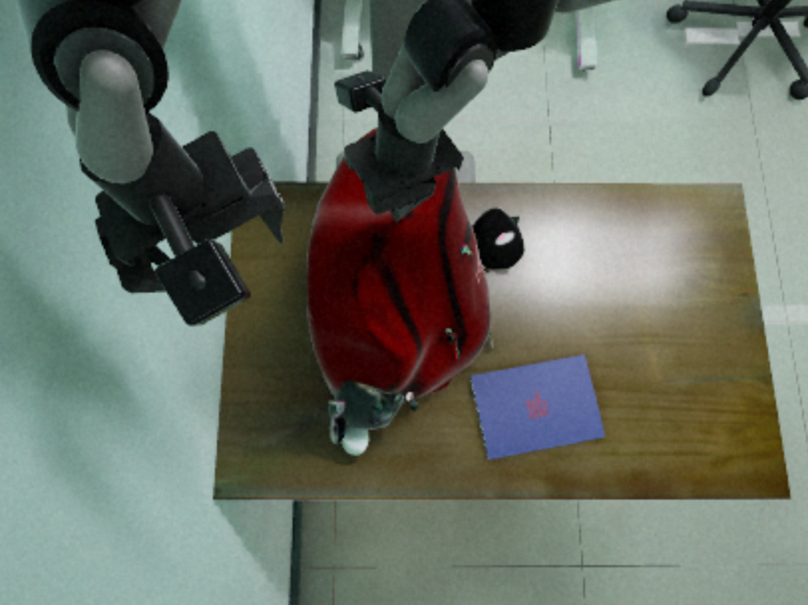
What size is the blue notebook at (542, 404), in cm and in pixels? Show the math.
Actual span: about 21.0 cm
Edge pixels: (479, 417), (594, 395)
Span in the image = sqrt((594 - 479)^2 + (417 - 395)^2) = 117 px
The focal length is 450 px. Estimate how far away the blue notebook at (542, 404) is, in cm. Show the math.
Distance from the camera = focal length * actual span / span in the image = 450 * 21.0 / 117 = 80.8 cm
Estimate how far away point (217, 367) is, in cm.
79.1
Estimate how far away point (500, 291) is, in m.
0.838
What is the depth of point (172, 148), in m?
0.283
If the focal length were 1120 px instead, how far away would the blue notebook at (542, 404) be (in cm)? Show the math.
Distance from the camera = focal length * actual span / span in the image = 1120 * 21.0 / 117 = 201.0 cm
